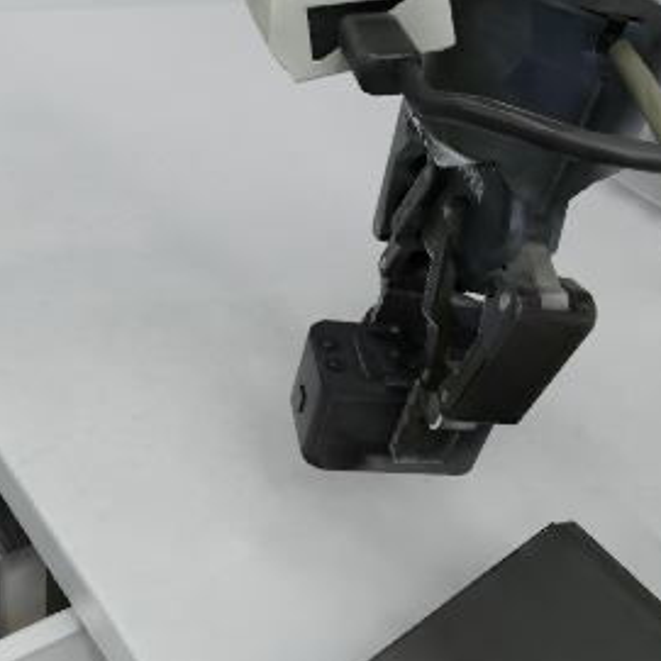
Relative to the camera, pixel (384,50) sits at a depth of 172 millimetres.
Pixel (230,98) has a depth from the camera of 781 millimetres.
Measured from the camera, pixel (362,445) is 343 millimetres away.
